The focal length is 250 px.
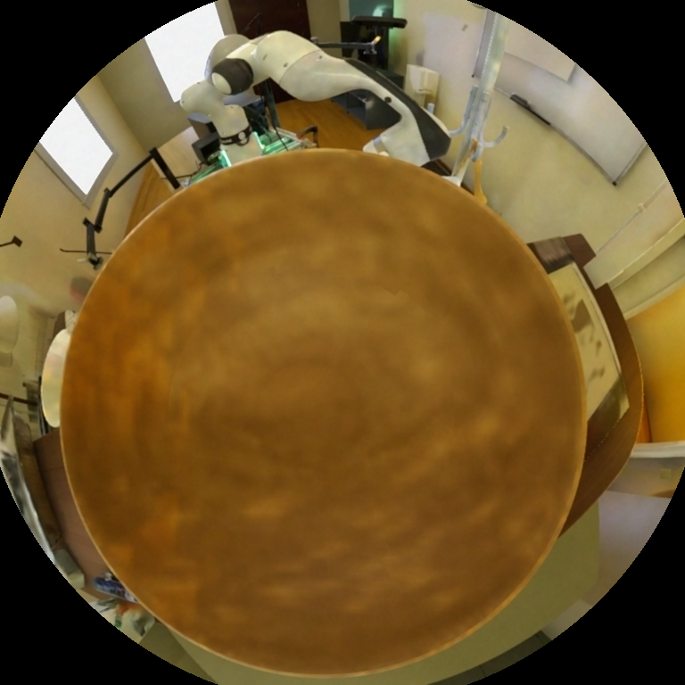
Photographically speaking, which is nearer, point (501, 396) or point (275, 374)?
point (501, 396)

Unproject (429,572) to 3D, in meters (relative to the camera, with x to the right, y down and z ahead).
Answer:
(0.047, 0.125, 0.090)

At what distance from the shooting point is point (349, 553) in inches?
4.89

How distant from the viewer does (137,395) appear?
0.141 meters

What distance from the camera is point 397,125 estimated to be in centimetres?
32.8

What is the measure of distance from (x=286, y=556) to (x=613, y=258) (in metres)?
0.469

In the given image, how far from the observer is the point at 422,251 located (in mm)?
146

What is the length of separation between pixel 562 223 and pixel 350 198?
66.53 inches

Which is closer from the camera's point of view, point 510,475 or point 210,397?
point 510,475

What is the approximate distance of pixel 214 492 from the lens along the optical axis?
0.149m

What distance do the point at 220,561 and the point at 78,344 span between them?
0.167 meters

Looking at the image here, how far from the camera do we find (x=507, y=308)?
0.368 ft

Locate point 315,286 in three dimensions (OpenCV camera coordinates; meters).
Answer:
(-0.021, -0.043, 0.191)

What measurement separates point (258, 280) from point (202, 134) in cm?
131.8

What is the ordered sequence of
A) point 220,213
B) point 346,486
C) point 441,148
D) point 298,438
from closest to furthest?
point 220,213, point 346,486, point 298,438, point 441,148

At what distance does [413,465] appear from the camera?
0.153 m

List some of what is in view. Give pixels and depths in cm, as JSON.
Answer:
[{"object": "white coat rack", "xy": [477, 112], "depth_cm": 39.0}, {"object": "wooden bowl", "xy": [249, 415], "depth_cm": 19.0}]

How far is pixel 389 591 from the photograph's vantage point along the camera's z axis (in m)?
0.089
